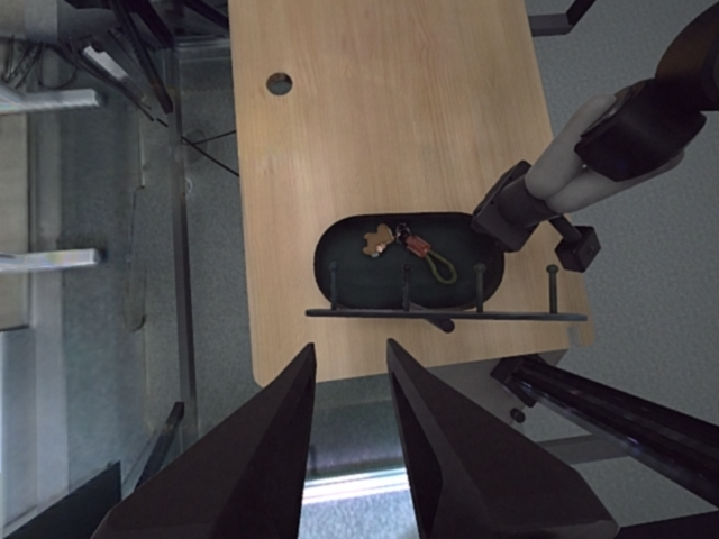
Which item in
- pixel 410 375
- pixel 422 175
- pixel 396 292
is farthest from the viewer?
pixel 422 175

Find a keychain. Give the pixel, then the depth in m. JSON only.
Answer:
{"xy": [380, 239], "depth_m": 0.382}

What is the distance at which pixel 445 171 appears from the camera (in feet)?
1.418

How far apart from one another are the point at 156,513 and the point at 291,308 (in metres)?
0.372

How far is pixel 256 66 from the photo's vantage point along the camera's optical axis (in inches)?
17.40

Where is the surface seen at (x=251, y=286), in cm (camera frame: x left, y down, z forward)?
(18.8, 3.0, 39.8)

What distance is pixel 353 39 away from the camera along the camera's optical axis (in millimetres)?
455

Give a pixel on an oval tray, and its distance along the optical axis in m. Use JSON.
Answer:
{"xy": [376, 279], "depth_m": 0.386}

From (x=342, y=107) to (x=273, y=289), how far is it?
365mm

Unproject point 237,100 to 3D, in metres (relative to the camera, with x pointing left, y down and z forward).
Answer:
(0.230, -0.319, 0.434)

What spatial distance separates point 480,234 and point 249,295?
1.331 feet

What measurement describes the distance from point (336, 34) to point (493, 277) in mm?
553

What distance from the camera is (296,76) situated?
1.452 ft

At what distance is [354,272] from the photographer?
1.270ft

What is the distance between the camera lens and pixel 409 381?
7.3 cm

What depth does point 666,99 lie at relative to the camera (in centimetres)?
15.9

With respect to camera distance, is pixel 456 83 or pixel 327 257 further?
pixel 456 83

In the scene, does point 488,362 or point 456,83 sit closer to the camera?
point 456,83

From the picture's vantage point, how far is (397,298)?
0.384 meters
